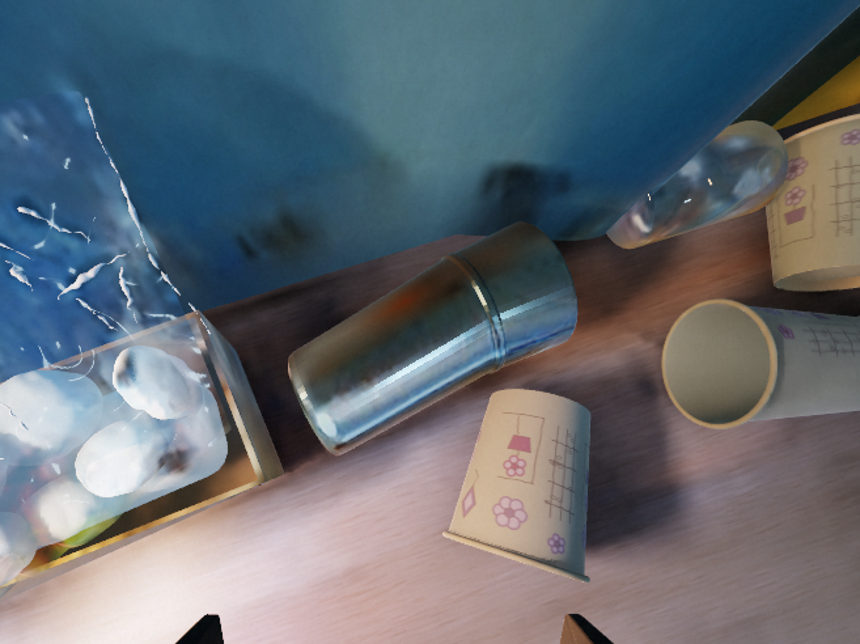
How far to the left or right of where the gripper is pointing is the shiny metal tumbler near (x=482, y=299)? A rough figure will do. Right by 2 inches.
How far to the left or right of where the gripper is pointing is the cream paper cup near (x=761, y=354)? A rough figure will do. Right by 10 inches.
How far to the left or right of where the gripper is pointing is the clear glass near (x=749, y=149)? A rough figure will do. Right by 8 inches.
How far to the left or right of where the gripper is pointing is pixel (x=148, y=447)? A rough figure will do. Left by 4 inches.
How far to the left or right of where the gripper is pointing is pixel (x=130, y=521)? A rough figure will do. Left by 6 inches.
Lateral offset direction of pixel (x=348, y=386) relative to the TCP: left or right? Left.
How far ahead along the tool axis is the shiny metal tumbler near (x=482, y=299) from the TCP? A rough figure will do. 5 inches.
